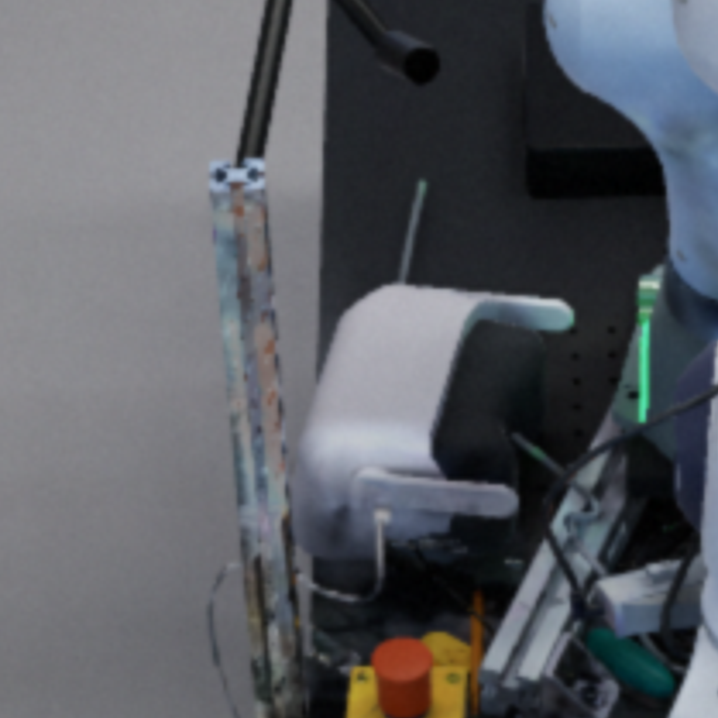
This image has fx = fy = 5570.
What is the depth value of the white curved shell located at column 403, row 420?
3.54 metres from the camera.
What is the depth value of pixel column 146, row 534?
4.63 metres from the camera.
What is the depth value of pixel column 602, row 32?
3.33 metres from the camera.
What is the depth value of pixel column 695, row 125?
3.36 metres from the camera.
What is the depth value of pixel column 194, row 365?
4.78 metres from the camera.
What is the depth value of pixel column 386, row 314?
3.62 metres from the camera.
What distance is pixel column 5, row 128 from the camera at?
5.02 metres from the camera.
